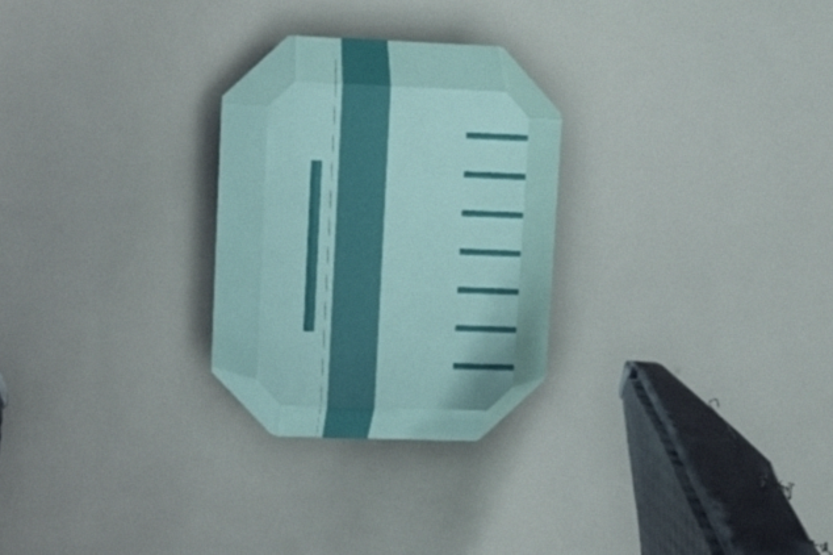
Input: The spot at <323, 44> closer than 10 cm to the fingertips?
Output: yep
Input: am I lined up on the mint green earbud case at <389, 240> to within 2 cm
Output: yep
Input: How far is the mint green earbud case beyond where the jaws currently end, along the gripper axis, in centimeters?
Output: 2 cm
